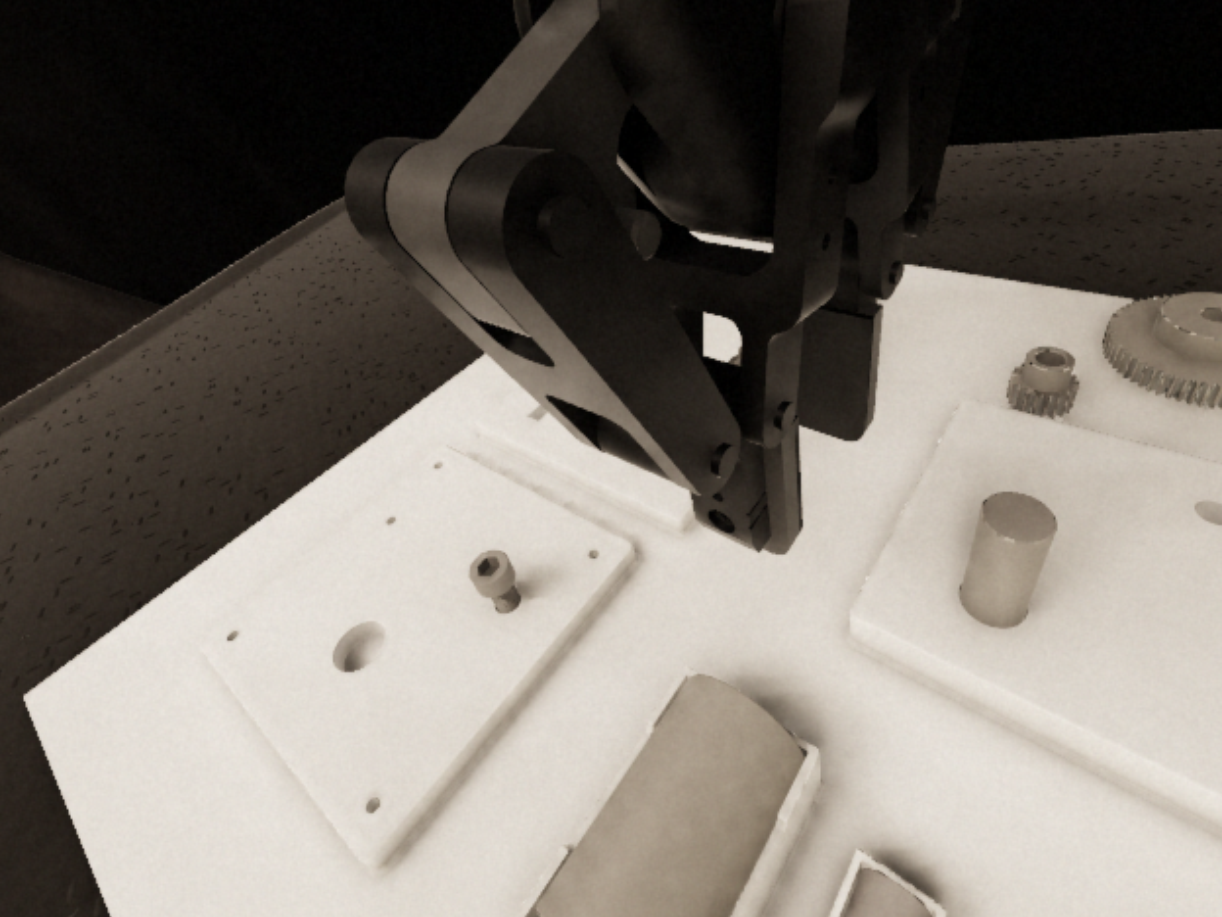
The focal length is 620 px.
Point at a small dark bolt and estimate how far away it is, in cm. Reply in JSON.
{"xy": [488, 569], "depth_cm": 19.7}
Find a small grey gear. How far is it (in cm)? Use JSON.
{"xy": [1054, 396], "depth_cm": 22.8}
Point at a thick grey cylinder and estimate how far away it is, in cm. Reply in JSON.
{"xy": [658, 890], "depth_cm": 11.8}
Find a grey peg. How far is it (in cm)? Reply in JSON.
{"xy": [1011, 530], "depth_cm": 14.5}
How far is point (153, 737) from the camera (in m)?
0.197
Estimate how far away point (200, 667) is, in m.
0.215
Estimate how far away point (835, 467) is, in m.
0.234
